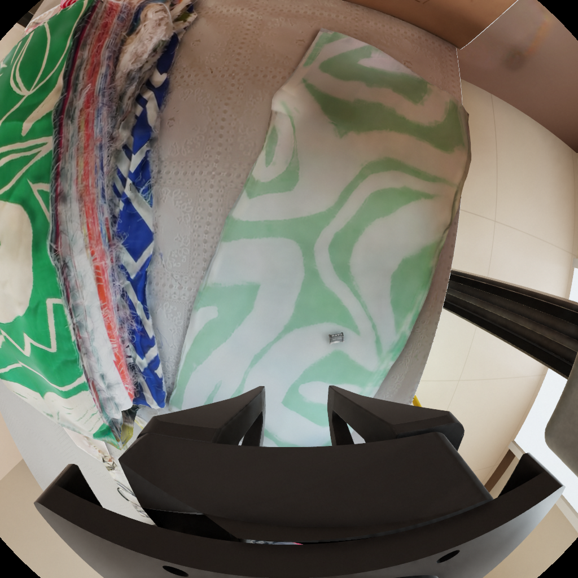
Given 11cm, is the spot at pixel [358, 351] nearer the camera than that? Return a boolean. False
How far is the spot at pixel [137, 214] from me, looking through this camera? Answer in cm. 24.2cm
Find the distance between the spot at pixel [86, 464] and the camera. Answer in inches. 13.2in
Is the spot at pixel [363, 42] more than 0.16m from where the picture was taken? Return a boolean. True
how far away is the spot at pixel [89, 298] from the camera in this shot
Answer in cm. 20.6cm
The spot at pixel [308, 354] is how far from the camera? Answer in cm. 26.3cm
